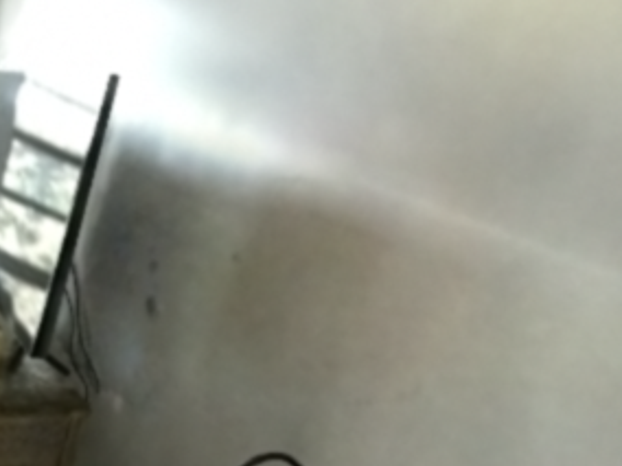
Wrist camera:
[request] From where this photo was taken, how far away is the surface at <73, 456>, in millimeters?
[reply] The camera is 1233 millimeters from the surface at <73, 456>.
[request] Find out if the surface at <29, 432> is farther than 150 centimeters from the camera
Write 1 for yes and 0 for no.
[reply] 0
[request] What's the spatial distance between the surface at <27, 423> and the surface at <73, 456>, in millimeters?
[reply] roughly 137 millimeters
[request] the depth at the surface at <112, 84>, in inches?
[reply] Around 43.6 inches.
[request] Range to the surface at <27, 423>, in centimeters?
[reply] Looks like 116.0 centimeters.
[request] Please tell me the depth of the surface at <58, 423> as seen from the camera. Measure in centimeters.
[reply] Around 120.6 centimeters.
